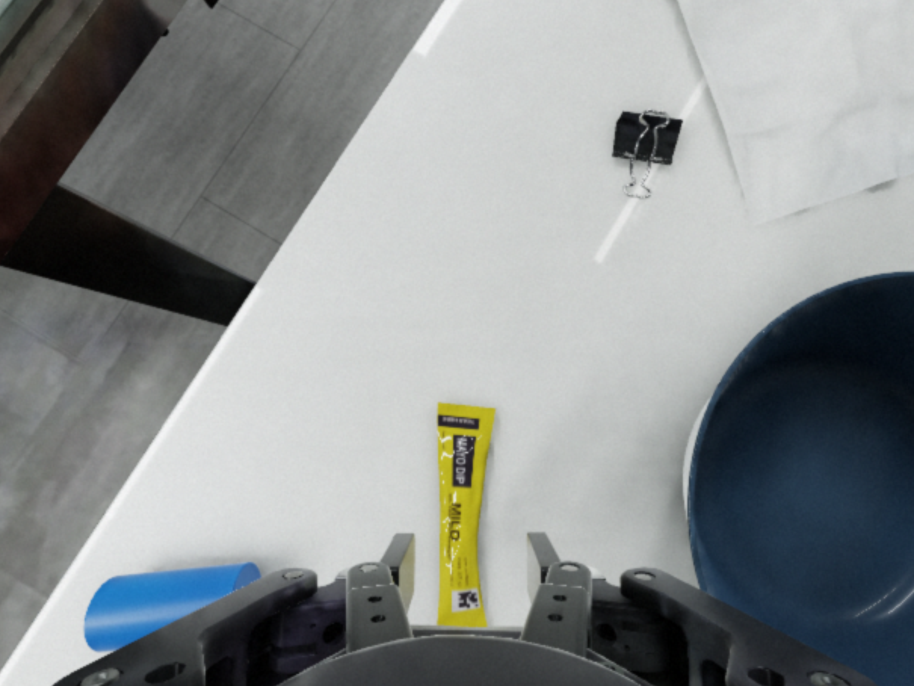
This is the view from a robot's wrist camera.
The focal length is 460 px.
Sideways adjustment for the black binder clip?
It comes to 8.9 cm to the right.
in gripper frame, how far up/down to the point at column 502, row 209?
The gripper's vertical error to the point at column 502, row 209, expressed in its own frame, is 15.7 cm up.
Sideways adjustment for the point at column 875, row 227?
It comes to 20.9 cm to the right.
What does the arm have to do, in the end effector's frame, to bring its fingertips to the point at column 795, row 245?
It's 16.7 cm to the right, 13.8 cm up and 5.2 cm forward in the gripper's frame.
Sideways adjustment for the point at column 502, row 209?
It comes to 1.6 cm to the right.
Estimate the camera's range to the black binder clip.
Estimated at 23.8 cm.
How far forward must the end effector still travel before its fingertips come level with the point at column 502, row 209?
5.1 cm.
